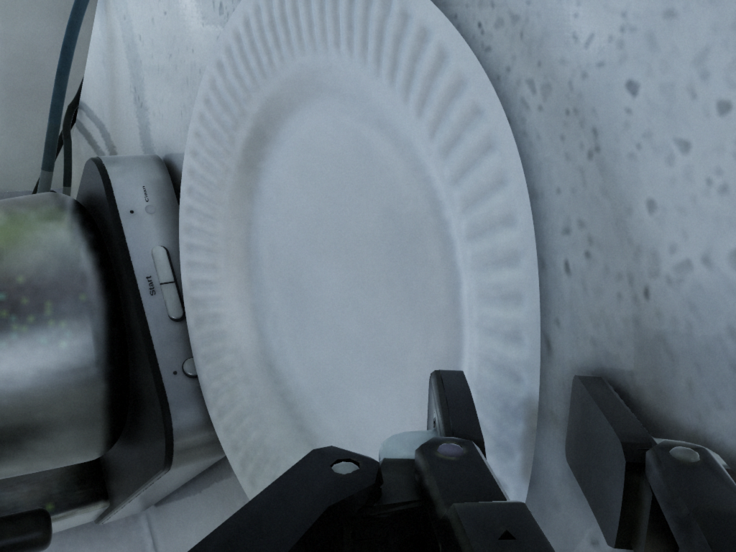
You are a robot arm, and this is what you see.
What's the distance from my viewpoint to the spot at pixel (624,370)? Answer in metres.
0.154 m

I want the one farther from the camera, the spot at pixel (528,2) or the spot at pixel (302,131).
The spot at pixel (302,131)

What is the depth value of the spot at pixel (208,375)? Answer in metres.
0.329 m

the depth at the spot at pixel (441,7)? Answer in metres.
0.187 m

What depth would a depth sensor at the camera report for the spot at pixel (84,468)? Answer in metres.
0.453 m

what is distance of the spot at pixel (397,376) to the camera
Answer in metres.
0.225 m

